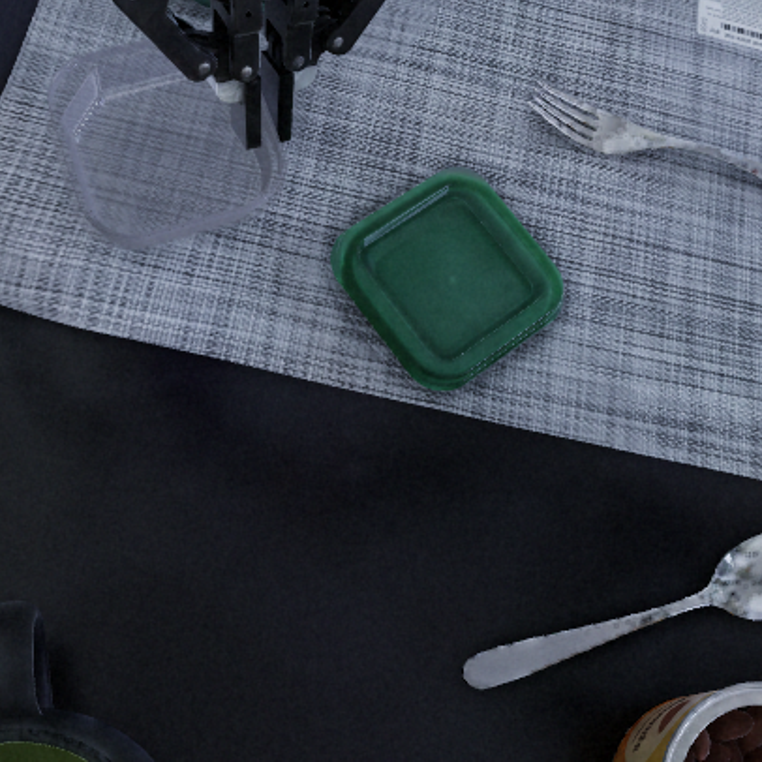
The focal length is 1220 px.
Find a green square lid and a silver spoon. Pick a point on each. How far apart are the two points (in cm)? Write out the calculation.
Green square lid: pixel (415, 254), depth ~ 56.4 cm
Silver spoon: pixel (738, 582), depth ~ 53.2 cm
Offset across the image ~ 20.0 cm
Depth offset = 56.4 - 53.2 = 3.2 cm
Distance = sqrt(offset across the image**2 + depth offset**2) = sqrt(20.0**2 + 3.2**2) = 20.3 cm
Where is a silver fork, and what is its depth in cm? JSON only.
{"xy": [610, 137], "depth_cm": 61.3}
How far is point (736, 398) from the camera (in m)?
0.567
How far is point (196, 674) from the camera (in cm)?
47.6
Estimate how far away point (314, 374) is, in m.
0.534
